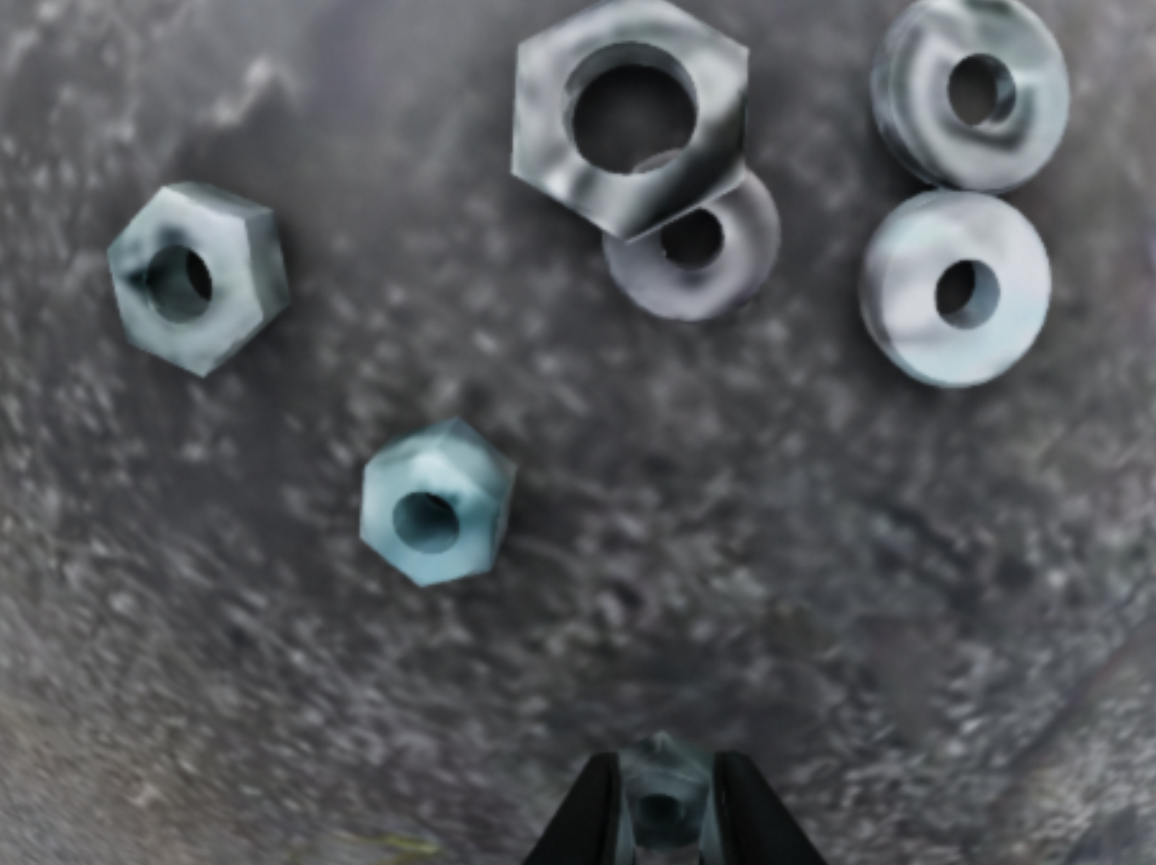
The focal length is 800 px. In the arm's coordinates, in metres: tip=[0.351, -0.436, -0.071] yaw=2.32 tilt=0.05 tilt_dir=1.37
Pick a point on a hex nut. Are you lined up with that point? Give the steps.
Hex nut: pixel (470, 542)
Spot straight below the gripper: (654, 690)
Offset right in the image ≈ -0.021 m
Offset up in the image ≈ 0.033 m
Image right, in the arm's axes = (cos(yaw), sin(yaw)) = (cos(2.32), sin(2.32)) = (-0.681, 0.732)
Image up, in the arm's axes = (-sin(yaw), cos(yaw)) = (-0.732, -0.681)
Move = offset right × image right + offset up × image up = -0.021 × (-0.681, 0.732) + 0.033 × (-0.732, -0.681) = (-0.010, -0.038) m
Goal = tip + move = (0.351, -0.436) + (-0.010, -0.038) = (0.341, -0.474) m
Length of the move = √((-0.010)² + (-0.038)²) = 0.039 m
Lined up (within 0.02 m)? 0.039 ≥ 0.02, so no
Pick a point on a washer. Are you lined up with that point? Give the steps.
Washer: pixel (899, 281)
Spot straight below the gripper: (654, 690)
Offset right in the image ≈ 0.026 m
Offset up in the image ≈ 0.060 m
Image right, in the arm's axes = (cos(yaw), sin(yaw)) = (cos(2.32), sin(2.32)) = (-0.681, 0.732)
Image up, in the arm's axes = (-sin(yaw), cos(yaw)) = (-0.732, -0.681)
Move = offset right × image right + offset up × image up = 0.026 × (-0.681, 0.732) + 0.060 × (-0.732, -0.681) = (-0.062, -0.022) m
Goal = tip + move = (0.351, -0.436) + (-0.062, -0.022) = (0.289, -0.458) m
Length of the move = √((-0.062)² + (-0.022)²) = 0.066 m
Lined up (within 0.02 m)? 0.066 ≥ 0.02, so no
